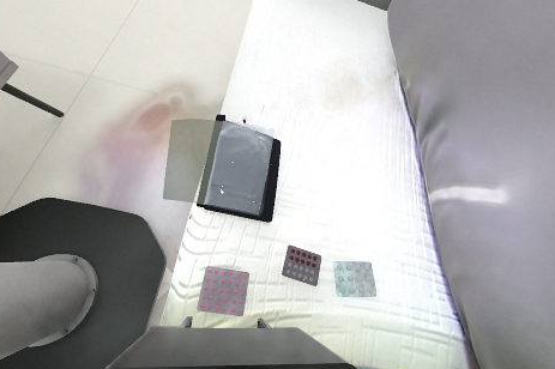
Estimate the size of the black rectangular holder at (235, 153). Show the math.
Actual span ≈ 21.6 cm
Edge pixels: (167, 157), (277, 173)
Span in the image = √((277 − 167)² + (173 − 157)²) = 111 px
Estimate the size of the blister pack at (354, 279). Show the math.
Actual span ≈ 5.8 cm
Edge pixels: (354, 261), (354, 296)
Span in the image = 296 − 261 = 35 px
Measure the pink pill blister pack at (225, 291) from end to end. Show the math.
Actual span ≈ 6.9 cm
Edge pixels: (201, 288), (246, 294)
Span in the image = √((246 − 201)² + (294 − 288)²) = 45 px
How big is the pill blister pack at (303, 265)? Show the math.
Actual span ≈ 6.4 cm
Edge pixels: (285, 259), (320, 271)
Span in the image = √((320 − 285)² + (271 − 259)²) = 37 px
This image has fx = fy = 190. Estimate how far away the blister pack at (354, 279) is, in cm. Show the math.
Distance from the camera = focal length × actual span ÷ span in the image = 190 × 5.8 ÷ 35 = 31.5 cm
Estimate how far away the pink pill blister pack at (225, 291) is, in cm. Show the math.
Distance from the camera = focal length × actual span ÷ span in the image = 190 × 6.9 ÷ 45 = 29.1 cm
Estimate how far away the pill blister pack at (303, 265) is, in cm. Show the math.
Distance from the camera = focal length × actual span ÷ span in the image = 190 × 6.4 ÷ 37 = 32.9 cm
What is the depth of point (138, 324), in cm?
53.1
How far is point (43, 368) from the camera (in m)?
0.47
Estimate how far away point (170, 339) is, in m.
0.14
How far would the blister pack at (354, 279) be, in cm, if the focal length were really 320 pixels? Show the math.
Distance from the camera = focal length × actual span ÷ span in the image = 320 × 5.8 ÷ 35 = 53.0 cm
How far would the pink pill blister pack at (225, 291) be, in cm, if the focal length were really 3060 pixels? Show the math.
Distance from the camera = focal length × actual span ÷ span in the image = 3060 × 6.9 ÷ 45 = 469.2 cm
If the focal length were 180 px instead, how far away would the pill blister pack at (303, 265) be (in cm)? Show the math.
Distance from the camera = focal length × actual span ÷ span in the image = 180 × 6.4 ÷ 37 = 31.1 cm
